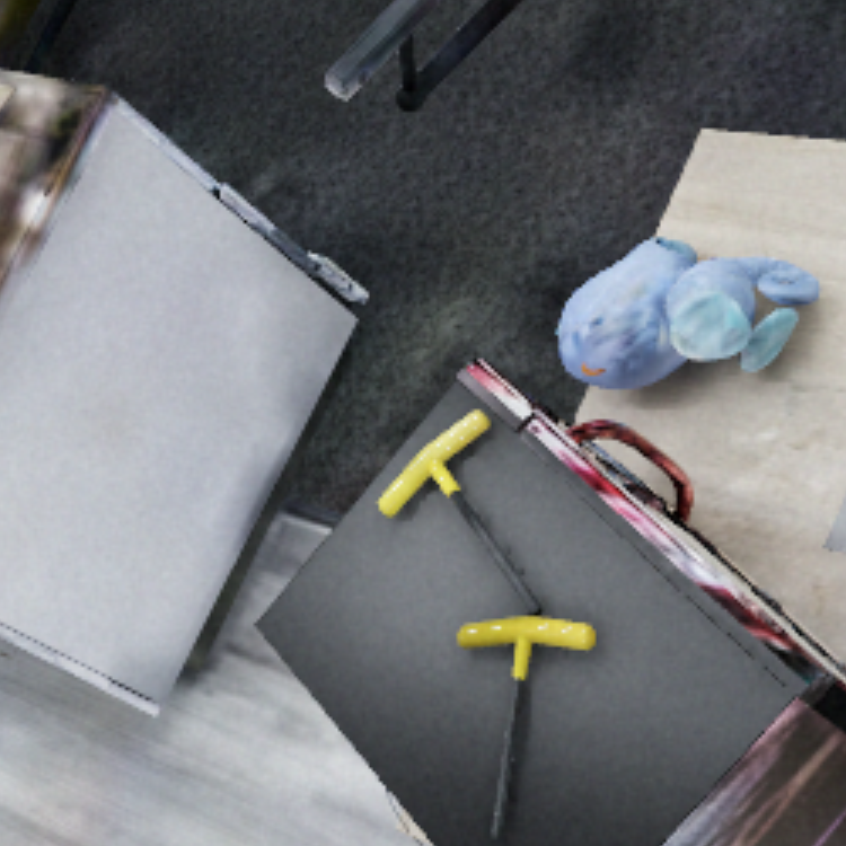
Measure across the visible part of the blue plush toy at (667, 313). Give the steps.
Actual span ~ 22.6 cm
Opposite edges: (562, 313), (794, 313)
Span in pixels = 794 - 562 = 232 px
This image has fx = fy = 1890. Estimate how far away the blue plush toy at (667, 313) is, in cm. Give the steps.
Depth = focal length * actual span / span in pixels = 1890 * 22.6 / 232 = 184.1 cm
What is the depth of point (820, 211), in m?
1.908
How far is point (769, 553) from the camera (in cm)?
180.7
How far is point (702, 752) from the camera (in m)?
1.464
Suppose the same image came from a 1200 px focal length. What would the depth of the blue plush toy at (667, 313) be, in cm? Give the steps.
Depth = focal length * actual span / span in pixels = 1200 * 22.6 / 232 = 116.9 cm
